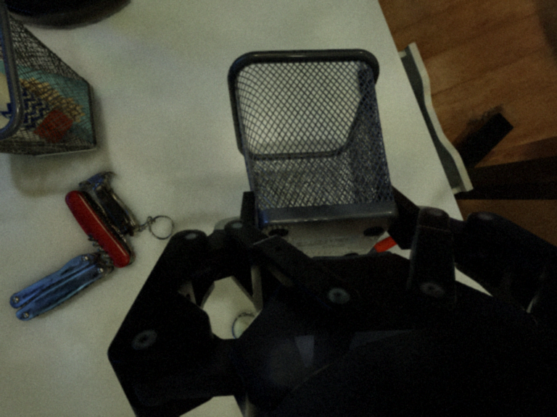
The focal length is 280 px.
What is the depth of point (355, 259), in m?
0.098
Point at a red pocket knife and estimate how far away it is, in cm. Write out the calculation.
Position in the image: (85, 208)
Edges: (71, 191), (126, 266)
Span in pixels = √((126 − 71)² + (266 − 191)²) = 93 px
Real span ≈ 9.1 cm
Depth = focal length × real span ÷ span in pixels = 280 × 9.1 ÷ 93 = 27.4 cm
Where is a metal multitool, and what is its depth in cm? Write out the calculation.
Position in the image: (74, 274)
Edges: (54, 272), (70, 298)
Span in pixels = √((70 − 54)² + (298 − 272)²) = 31 px
Real span ≈ 3.1 cm
Depth = focal length × real span ÷ span in pixels = 280 × 3.1 ÷ 31 = 28.0 cm
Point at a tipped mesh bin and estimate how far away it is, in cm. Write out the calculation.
Position in the image: (350, 230)
Edges: (244, 161), (383, 142)
Span in pixels = √((383 − 244)² + (161 − 142)²) = 140 px
Real span ≈ 7.7 cm
Depth = focal length × real span ÷ span in pixels = 280 × 7.7 ÷ 140 = 15.4 cm
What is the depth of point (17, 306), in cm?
26.9
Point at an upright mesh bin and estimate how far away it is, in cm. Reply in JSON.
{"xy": [6, 31], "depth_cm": 17.6}
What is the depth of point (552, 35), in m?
1.053
